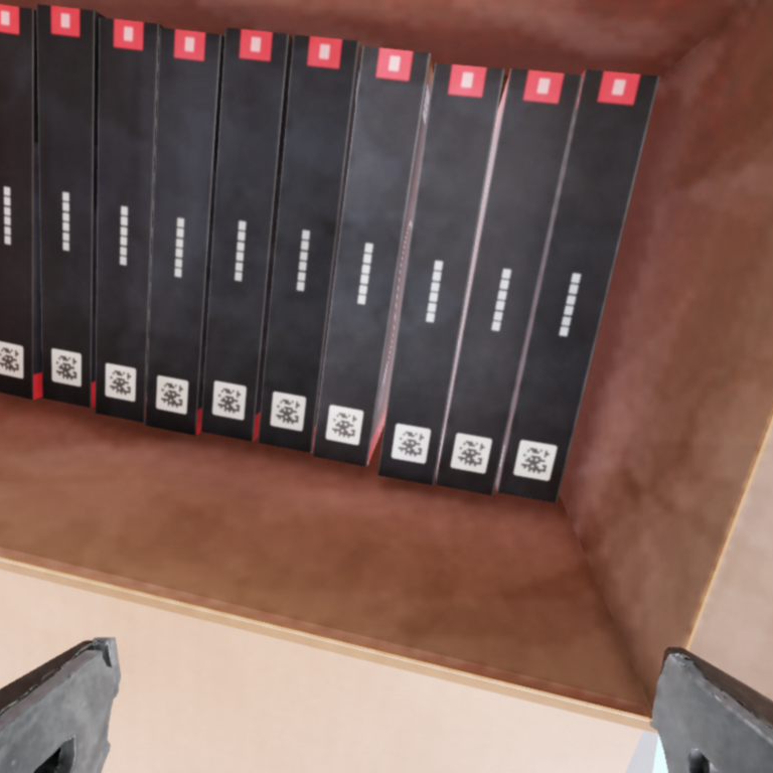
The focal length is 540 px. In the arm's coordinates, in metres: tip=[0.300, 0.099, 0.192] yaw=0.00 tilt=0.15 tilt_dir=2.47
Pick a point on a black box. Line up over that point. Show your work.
Black box: pixel (118, 261)
Spot straight below the gripper: (427, 406)
Error right in the picture: about -0.148 m
Error up in the picture: about 0.066 m
Picture right, in the arm's axes = (cos(yaw), sin(yaw)) = (cos(0.00), sin(0.00)) = (1.000, 0.000)
Picture up, in the arm's axes = (-sin(yaw), cos(yaw)) = (0.000, 1.000)
Move = error right * picture right + error up * picture up = -0.148 * (1.000, 0.000) + 0.066 * (0.000, 1.000) = (-0.148, 0.066) m
New position = tip + move = (0.300, 0.099) + (-0.148, 0.066) = (0.152, 0.165) m
Length of the move = sqrt((-0.148)^2 + 0.066^2) = 0.162 m
Lined up before the move (within 0.02 m)? 0.162 >= 0.02, so no
